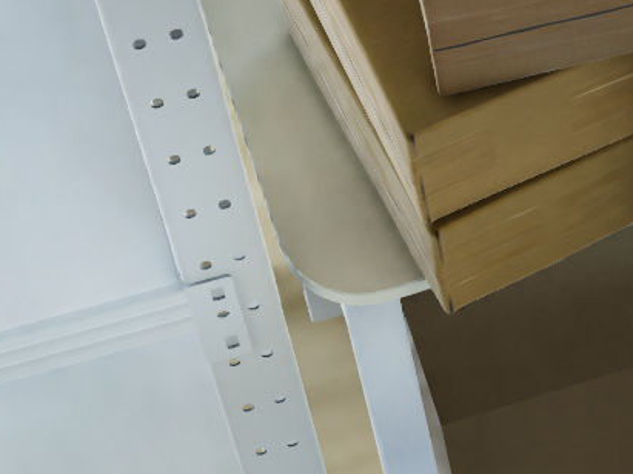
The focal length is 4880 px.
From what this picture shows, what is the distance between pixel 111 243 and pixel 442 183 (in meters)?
0.194

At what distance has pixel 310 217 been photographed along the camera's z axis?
8.516 feet

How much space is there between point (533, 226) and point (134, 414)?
17.41 inches

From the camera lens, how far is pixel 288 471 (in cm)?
275.2

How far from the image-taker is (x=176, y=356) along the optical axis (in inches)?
114.23

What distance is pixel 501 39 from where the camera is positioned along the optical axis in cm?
235.2

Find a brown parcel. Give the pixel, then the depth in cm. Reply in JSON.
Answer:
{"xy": [530, 213], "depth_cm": 250.5}

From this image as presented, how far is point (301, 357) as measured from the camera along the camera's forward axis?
132.82 inches

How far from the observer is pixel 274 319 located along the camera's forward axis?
257.9 cm

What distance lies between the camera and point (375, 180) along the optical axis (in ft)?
8.465

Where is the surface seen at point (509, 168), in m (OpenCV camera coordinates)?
(0.097, -0.035, 2.460)

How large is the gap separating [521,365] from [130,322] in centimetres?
43.3

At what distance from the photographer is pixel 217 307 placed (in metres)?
2.545

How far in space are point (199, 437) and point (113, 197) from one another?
1.180 ft

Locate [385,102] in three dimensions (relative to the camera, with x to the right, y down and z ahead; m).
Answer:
(0.034, -0.066, 2.403)
